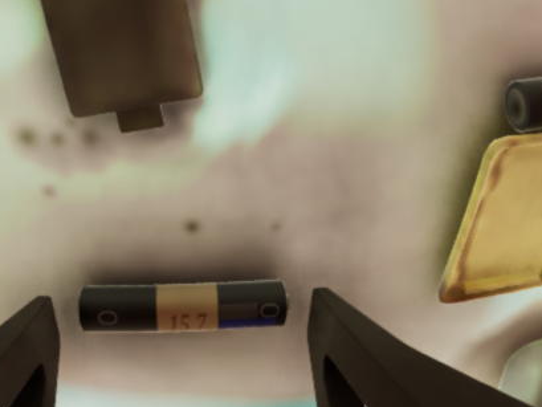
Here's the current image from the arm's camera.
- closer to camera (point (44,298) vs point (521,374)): point (44,298)
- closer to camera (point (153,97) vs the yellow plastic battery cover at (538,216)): point (153,97)
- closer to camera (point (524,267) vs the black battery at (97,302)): black battery at (97,302)
